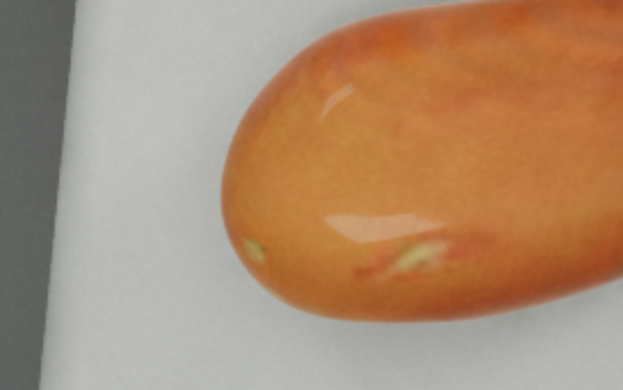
<question>Could you check if the orange oval fruit at pixel x=393, y=226 is closer to the camera than 0.9 m?</question>
<answer>Yep</answer>
<question>Tell me the distance between the camera and pixel x=101, y=108. Give it in metres. Number only.</question>
<answer>0.803</answer>
<question>Tell me the distance from the viewpoint to pixel x=199, y=137. Give it in metres. Number only.</question>
<answer>0.801</answer>
<question>In this picture, how far from the camera is pixel x=336, y=53? Give it in metres. Number only.</question>
<answer>0.748</answer>
